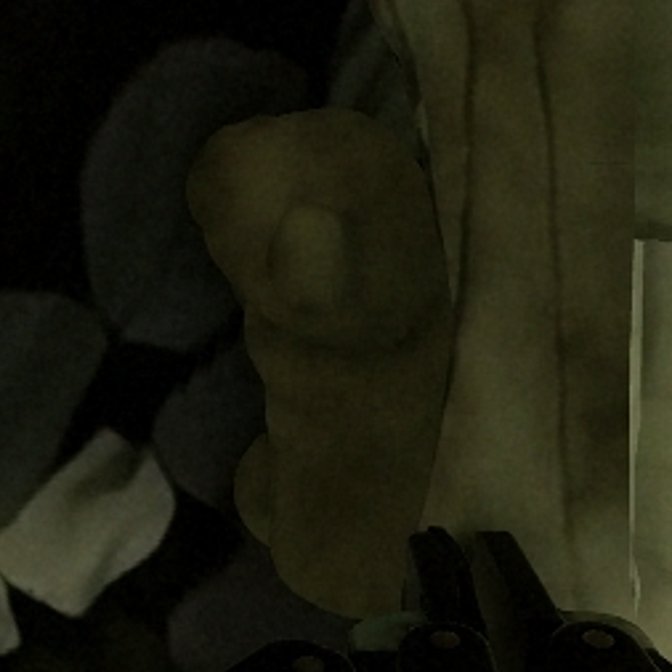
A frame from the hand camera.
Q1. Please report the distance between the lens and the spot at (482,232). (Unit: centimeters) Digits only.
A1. 19.5

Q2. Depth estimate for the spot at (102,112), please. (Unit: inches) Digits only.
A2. 11.4

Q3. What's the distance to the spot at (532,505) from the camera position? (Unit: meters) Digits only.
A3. 0.177

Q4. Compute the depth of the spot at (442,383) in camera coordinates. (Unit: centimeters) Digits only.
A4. 29.2

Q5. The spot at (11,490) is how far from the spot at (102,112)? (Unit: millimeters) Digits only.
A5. 153

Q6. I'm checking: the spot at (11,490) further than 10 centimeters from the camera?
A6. yep

